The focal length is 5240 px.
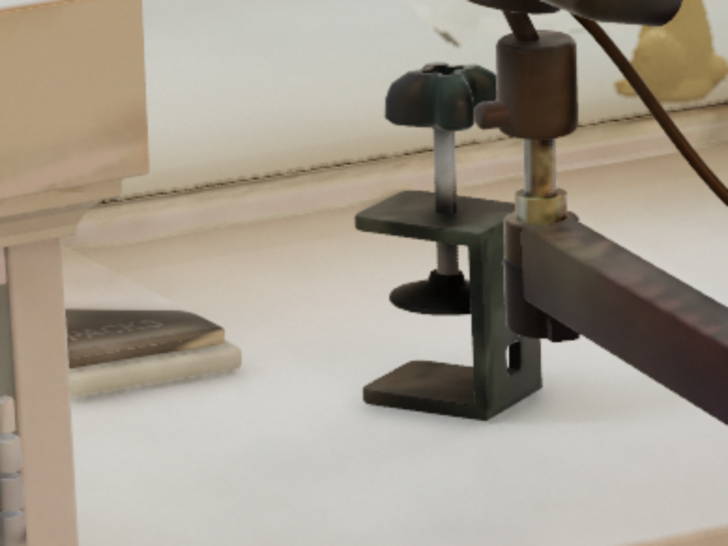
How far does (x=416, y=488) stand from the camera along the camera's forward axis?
1.843m

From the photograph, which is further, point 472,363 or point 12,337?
point 472,363

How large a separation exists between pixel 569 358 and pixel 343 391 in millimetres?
93

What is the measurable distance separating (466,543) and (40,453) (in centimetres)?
17.0

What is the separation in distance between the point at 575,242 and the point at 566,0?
9.6 cm

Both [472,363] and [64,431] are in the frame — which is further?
[472,363]

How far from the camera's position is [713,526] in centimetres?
179.6

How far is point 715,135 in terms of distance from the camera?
229.2 centimetres

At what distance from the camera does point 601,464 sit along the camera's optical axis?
1.864 metres

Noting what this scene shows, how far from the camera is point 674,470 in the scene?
1.855 meters

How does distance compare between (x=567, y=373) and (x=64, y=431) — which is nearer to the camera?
(x=64, y=431)

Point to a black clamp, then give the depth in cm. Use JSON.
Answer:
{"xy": [423, 96], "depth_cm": 190.4}

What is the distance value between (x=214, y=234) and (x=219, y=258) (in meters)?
0.038

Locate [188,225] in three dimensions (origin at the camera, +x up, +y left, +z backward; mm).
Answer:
(20, 73, -2180)

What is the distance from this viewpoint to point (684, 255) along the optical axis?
2123 millimetres

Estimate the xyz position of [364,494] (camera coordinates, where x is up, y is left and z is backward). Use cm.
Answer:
(-7.8, 0.0, -183.9)

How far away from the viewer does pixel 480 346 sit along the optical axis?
1.906 m

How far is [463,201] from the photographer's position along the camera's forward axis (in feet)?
6.360
